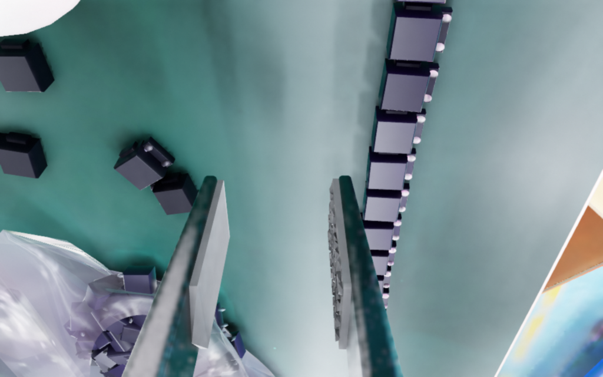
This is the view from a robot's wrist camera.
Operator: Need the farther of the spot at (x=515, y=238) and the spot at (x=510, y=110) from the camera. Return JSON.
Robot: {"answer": "spot at (x=515, y=238)"}
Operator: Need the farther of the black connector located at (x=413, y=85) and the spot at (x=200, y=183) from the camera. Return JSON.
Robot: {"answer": "spot at (x=200, y=183)"}
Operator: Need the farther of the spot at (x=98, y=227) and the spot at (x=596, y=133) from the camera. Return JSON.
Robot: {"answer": "spot at (x=98, y=227)"}
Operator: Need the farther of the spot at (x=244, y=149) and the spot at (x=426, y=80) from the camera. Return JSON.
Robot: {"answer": "spot at (x=244, y=149)"}
